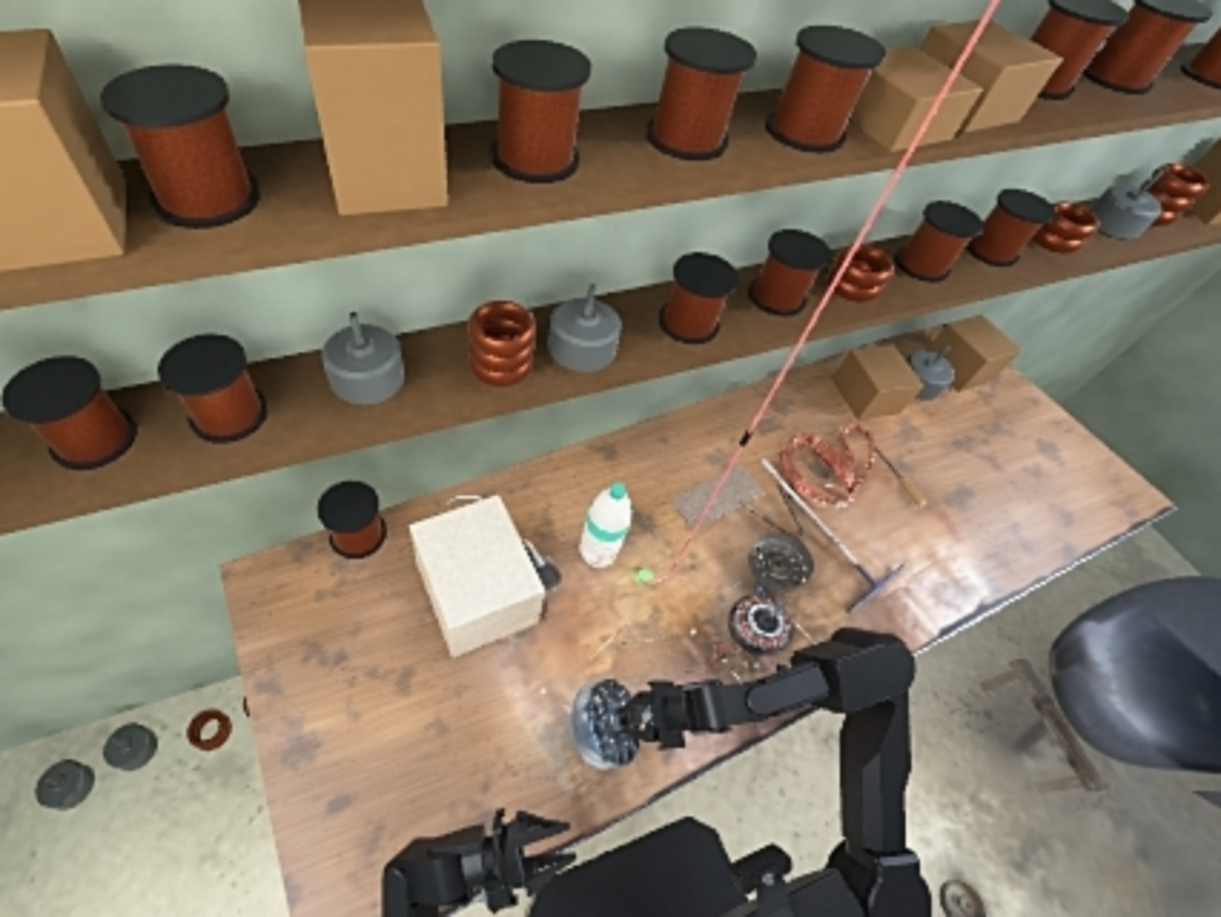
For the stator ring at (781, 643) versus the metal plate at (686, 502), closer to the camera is the stator ring.
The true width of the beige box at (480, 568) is 0.22 metres.
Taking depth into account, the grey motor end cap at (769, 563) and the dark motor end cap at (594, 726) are 0.66 metres apart.
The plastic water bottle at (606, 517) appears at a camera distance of 1.27 metres.
